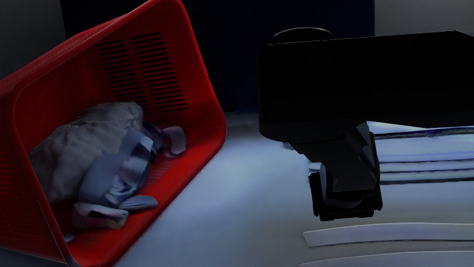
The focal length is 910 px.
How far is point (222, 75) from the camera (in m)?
1.996
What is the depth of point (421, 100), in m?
0.943
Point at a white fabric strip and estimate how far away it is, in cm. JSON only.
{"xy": [392, 233], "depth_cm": 150.3}
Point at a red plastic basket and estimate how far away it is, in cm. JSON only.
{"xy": [6, 111], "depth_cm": 136.0}
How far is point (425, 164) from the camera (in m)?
1.706
